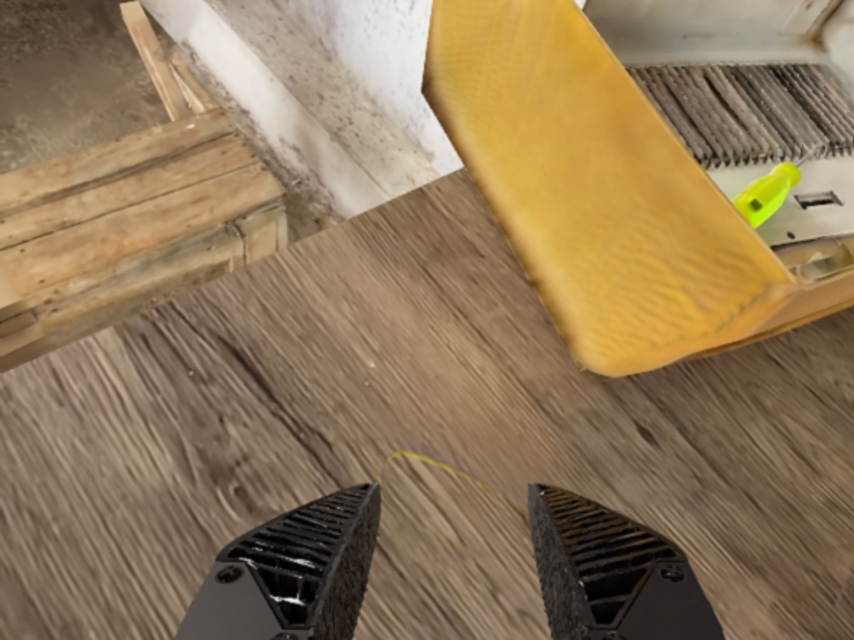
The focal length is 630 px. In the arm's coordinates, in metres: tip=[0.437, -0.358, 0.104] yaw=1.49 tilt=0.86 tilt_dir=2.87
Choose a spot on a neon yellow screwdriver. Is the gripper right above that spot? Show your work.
Neon yellow screwdriver: pixel (759, 209)
Where the gripper would land: (405, 569)
Error right in the picture ≈ 0.193 m
Error up in the picture ≈ 0.199 m
Picture right, in the arm's axes = (cos(yaw), sin(yaw)) = (cos(1.49), sin(1.49)) = (0.081, 0.997)
Picture up, in the arm's axes = (-sin(yaw), cos(yaw)) = (-0.997, 0.081)
Move = error right × picture right + error up × picture up = 0.193 × (0.081, 0.997) + 0.199 × (-0.997, 0.081) = (-0.183, 0.209) m
Goal = tip + move = (0.437, -0.358) + (-0.183, 0.209) = (0.254, -0.149) m
Length of the move = √((-0.183)² + 0.209²) = 0.278 m
Lined up (within 0.02 m)? 0.278 ≥ 0.02, so no
